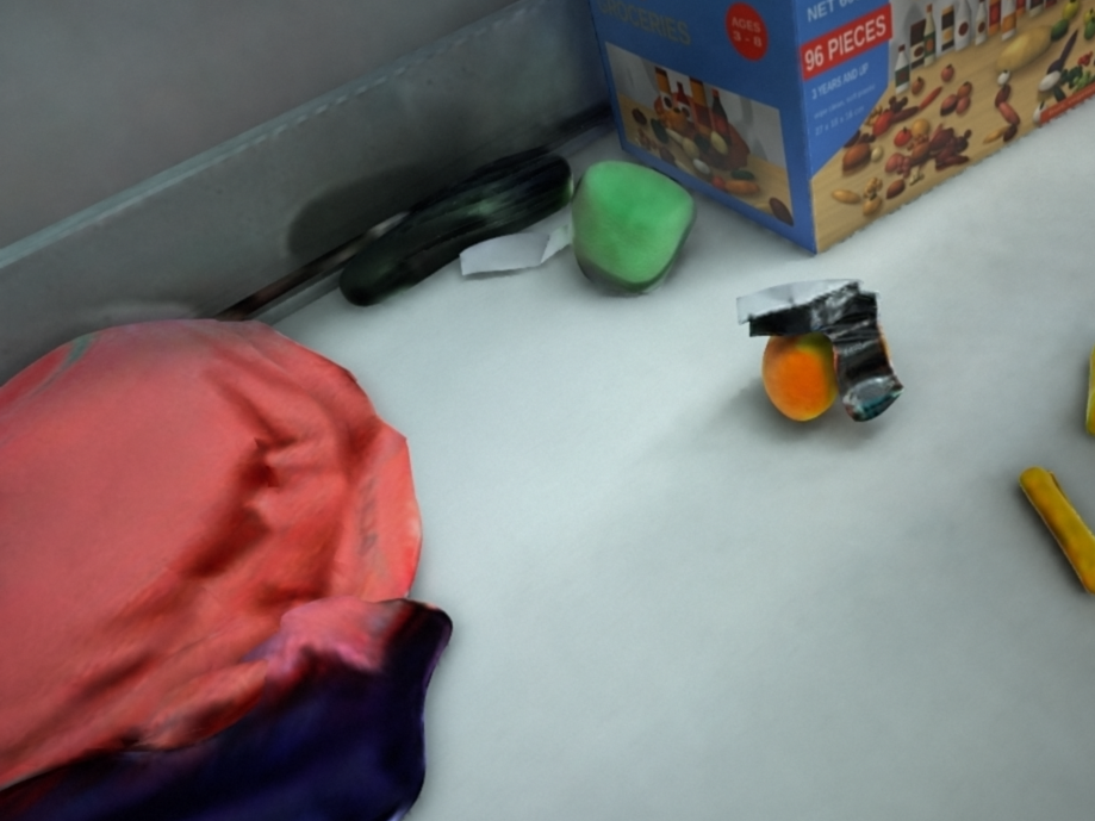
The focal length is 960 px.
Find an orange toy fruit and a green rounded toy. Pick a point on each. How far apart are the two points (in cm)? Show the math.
Orange toy fruit: pixel (806, 340), depth ≈ 40.2 cm
Green rounded toy: pixel (647, 207), depth ≈ 50.0 cm
Offset across the image ≈ 9.6 cm
Depth offset = 50.0 − 40.2 = 9.8 cm
Straight-line distance = √(offset across the image² + depth offset²) = √(9.6² + 9.8²) = 13.7 cm
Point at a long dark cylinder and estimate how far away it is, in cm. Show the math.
Position in the image: (514, 196)
Opposite edges: (339, 287), (570, 166)
Span in the image = √((570 − 339)² + (287 − 166)²) = 261 px
Physical span ≈ 16.4 cm
Depth = focal length × physical span / span in the image = 960 × 16.4 / 261 = 60.3 cm
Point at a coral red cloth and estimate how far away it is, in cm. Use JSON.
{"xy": [224, 428], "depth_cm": 46.5}
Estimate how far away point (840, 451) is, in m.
0.405
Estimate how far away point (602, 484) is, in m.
0.420
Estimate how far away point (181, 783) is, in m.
0.329
